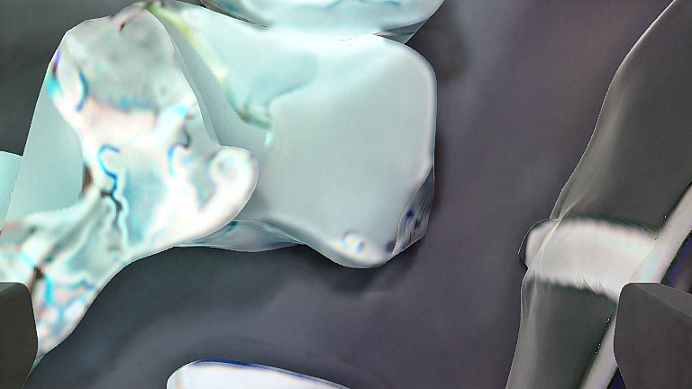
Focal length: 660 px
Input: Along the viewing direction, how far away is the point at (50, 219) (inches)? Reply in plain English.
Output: From the lens, the point at (50, 219) is about 6.4in away.
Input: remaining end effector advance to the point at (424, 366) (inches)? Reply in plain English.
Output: Measured along the approach axis, the fingertips are short of the point at (424, 366) by 3.2in.
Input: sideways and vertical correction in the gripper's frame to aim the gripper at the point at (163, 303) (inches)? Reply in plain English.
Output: To line the gripper up with the point at (163, 303) in its own frame, it should move 1.8in to the left and 1.5in down.
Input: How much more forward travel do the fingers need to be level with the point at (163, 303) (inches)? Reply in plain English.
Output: Along the gripper's pointing direction, the point at (163, 303) lies ahead of the fingertips by 3.2in.
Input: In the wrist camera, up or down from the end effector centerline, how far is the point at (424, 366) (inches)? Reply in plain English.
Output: Aligning the fingers with the point at (424, 366), as seen in the wrist camera, takes a vertical move of 2.3in down.
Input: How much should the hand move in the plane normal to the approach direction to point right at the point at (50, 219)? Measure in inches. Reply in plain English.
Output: To center the point at (50, 219) on the tool axis, the gripper moves 2.7in to the left and 0.5in down.
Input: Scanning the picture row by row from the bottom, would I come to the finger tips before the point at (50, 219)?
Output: Yes.
